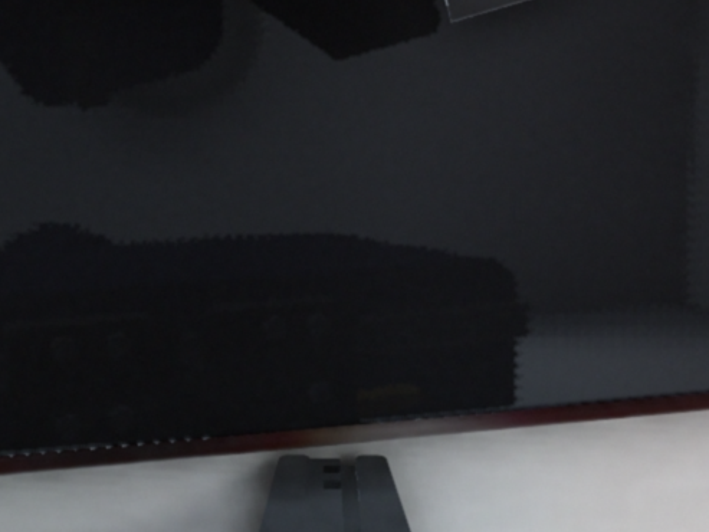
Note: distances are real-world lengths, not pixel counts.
(1) Kindly provide the distance between the spot at pixel (x=393, y=135) and the spot at pixel (x=69, y=213). A rough figure will do.
Solution: about 3cm
(2) Is the spot at pixel (x=393, y=135) more than 6cm from where the picture was taken?
Solution: yes
(3) Estimate the true distance between the spot at pixel (x=627, y=437) and the spot at pixel (x=626, y=381). A rough figure will do.
Solution: about 2cm
